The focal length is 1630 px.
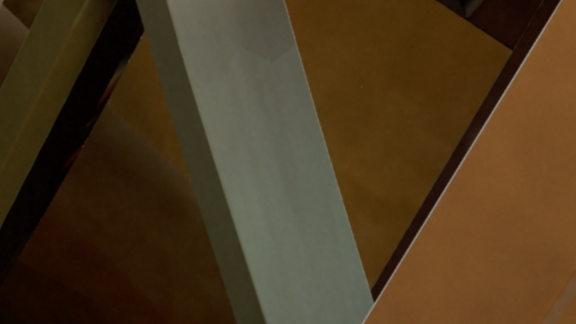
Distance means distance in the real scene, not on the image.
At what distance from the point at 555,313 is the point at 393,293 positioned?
0.058 metres

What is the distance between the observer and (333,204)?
0.821 m

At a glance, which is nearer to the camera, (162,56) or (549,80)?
(549,80)

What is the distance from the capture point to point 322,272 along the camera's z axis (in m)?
0.801

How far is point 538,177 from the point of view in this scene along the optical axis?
54.6cm

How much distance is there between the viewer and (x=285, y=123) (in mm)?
795

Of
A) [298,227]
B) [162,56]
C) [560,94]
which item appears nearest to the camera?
[560,94]

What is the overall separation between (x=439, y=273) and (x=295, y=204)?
0.753 ft

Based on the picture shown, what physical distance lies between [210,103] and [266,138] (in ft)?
0.149

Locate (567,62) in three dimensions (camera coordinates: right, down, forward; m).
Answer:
(0.092, -0.033, 0.538)

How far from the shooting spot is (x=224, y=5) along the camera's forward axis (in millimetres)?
766

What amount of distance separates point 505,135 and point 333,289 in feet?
0.889

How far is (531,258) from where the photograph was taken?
54.9 cm

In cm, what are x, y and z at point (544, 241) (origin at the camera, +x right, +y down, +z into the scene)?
(8.6, 2.7, 54.6)

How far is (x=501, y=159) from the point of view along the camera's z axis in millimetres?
552

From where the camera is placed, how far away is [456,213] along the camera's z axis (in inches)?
22.15

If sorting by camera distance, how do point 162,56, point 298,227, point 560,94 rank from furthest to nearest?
point 298,227 → point 162,56 → point 560,94

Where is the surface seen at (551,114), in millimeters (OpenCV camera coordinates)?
(87, -16, 542)

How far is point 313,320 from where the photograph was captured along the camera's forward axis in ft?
2.582

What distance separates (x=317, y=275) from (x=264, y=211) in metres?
0.051

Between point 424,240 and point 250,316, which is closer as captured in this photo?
point 424,240

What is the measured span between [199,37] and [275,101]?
0.209 feet

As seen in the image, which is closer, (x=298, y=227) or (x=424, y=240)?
(x=424, y=240)
